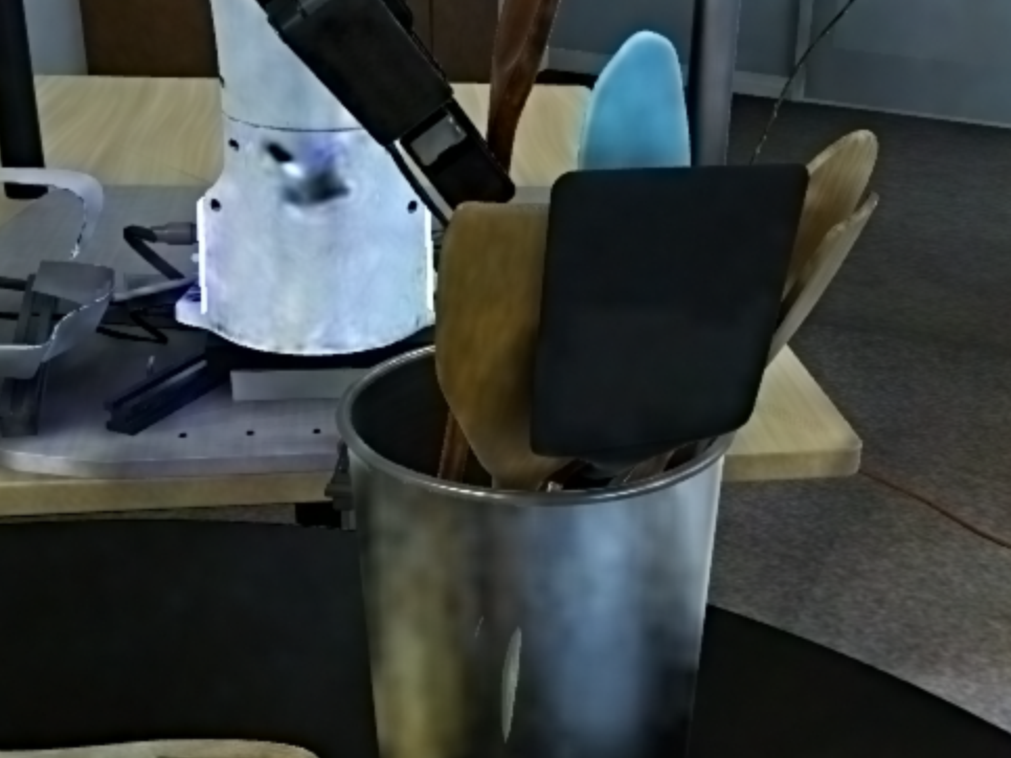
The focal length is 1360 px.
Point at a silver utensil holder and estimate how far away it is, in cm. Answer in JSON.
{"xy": [559, 694], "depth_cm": 47.2}
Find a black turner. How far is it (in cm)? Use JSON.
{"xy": [652, 342], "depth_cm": 38.1}
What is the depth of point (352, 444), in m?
0.459
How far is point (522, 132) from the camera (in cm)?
167.1
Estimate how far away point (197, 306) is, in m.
0.904
